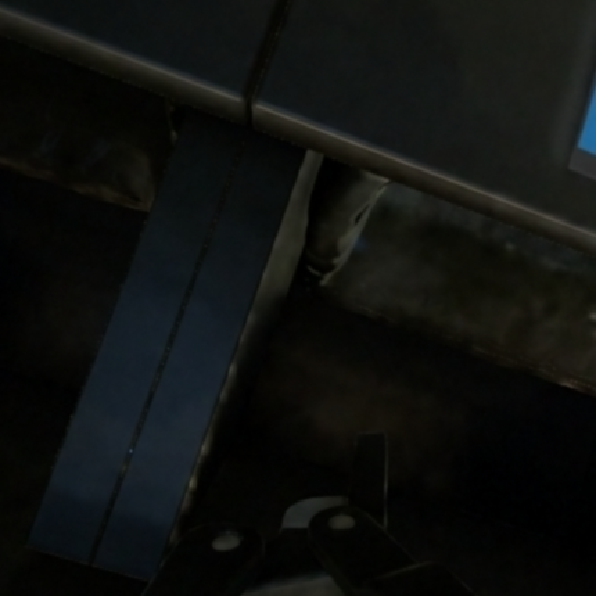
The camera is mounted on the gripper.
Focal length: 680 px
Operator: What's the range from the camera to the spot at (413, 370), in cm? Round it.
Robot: 81 cm
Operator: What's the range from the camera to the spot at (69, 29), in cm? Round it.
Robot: 20 cm
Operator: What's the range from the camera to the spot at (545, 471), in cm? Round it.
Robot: 80 cm
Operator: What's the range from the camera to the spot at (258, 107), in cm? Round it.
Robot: 20 cm
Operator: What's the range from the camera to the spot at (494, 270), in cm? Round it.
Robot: 62 cm
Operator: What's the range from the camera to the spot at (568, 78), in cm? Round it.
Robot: 21 cm
